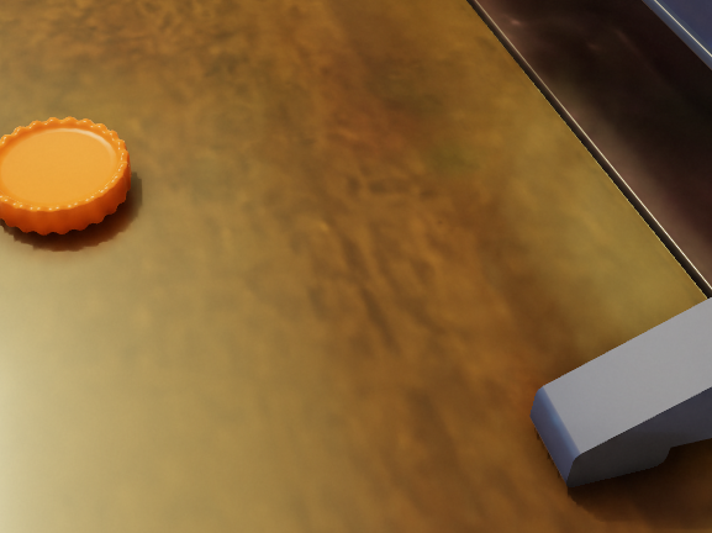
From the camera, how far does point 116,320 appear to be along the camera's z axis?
0.198m

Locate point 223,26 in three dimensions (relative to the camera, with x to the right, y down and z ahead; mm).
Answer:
(-35, -64, 270)

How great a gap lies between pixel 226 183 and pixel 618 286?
0.276 feet

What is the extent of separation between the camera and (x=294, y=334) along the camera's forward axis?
0.199 meters

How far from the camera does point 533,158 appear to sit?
24.0 cm

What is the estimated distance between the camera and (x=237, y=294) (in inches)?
8.08

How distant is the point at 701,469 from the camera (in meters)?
0.185

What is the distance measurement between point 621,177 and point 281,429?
10.1 cm

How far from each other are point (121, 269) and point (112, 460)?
0.147ft

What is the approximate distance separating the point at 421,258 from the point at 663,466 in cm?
6.0

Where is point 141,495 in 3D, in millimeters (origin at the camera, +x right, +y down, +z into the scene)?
(-36, 38, 173)

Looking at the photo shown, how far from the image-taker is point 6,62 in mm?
254

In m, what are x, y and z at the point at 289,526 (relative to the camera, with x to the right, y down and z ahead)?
(-0.011, 0.042, 0.172)

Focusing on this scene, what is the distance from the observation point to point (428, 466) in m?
0.181

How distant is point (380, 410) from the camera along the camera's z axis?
0.619 feet

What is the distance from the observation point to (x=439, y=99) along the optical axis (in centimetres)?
25.3
